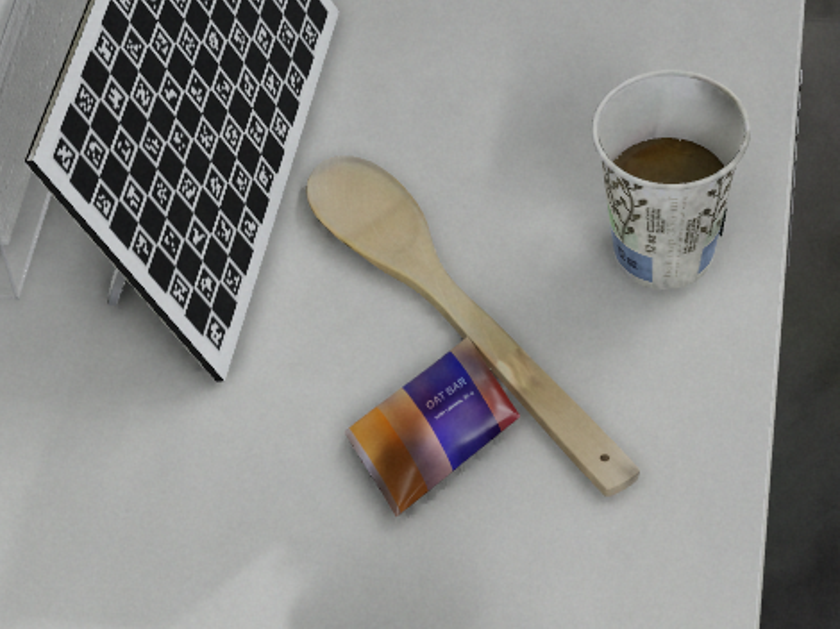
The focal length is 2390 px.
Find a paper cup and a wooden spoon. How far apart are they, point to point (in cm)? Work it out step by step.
Paper cup: at (656, 161), depth ≈ 141.5 cm
Wooden spoon: at (361, 192), depth ≈ 149.6 cm
Difference in the image plane ≈ 17.2 cm
Depth difference = 149.6 − 141.5 = 8.1 cm
Total distance = √(difference in the image plane² + depth difference²) = √(17.2² + 8.1²) = 19.0 cm
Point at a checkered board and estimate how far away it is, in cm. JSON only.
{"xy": [168, 93], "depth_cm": 141.5}
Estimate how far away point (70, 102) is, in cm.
133.2
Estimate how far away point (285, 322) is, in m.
1.447
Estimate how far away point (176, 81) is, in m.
1.423
